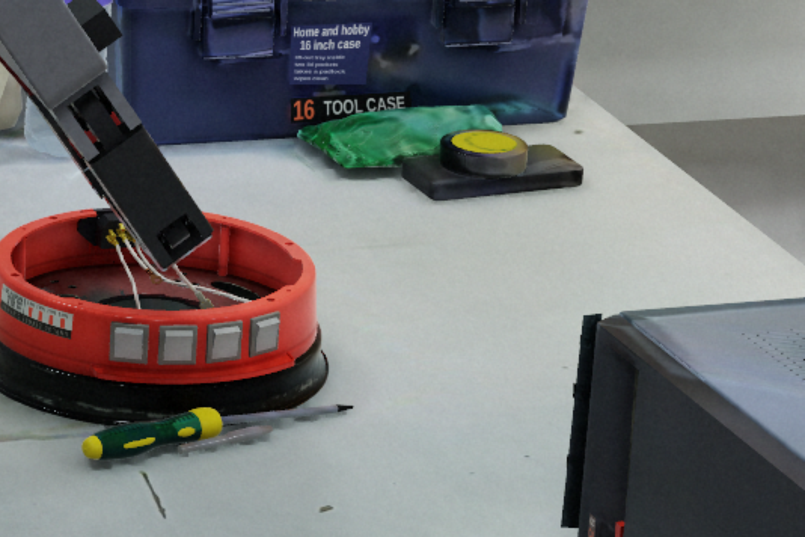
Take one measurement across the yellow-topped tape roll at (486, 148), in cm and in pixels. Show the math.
True size ≈ 6.6 cm
Edge pixels: (439, 153), (527, 153)
Size in the image = 527 − 439 = 88 px
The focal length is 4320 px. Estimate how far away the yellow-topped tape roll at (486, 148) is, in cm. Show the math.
Distance from the camera = focal length × true size / size in the image = 4320 × 6.6 / 88 = 324.0 cm
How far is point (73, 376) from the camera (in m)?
2.78
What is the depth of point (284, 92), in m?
3.32
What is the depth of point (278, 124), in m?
3.33
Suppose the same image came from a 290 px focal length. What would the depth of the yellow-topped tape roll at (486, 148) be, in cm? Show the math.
Distance from the camera = focal length × true size / size in the image = 290 × 6.6 / 88 = 21.8 cm
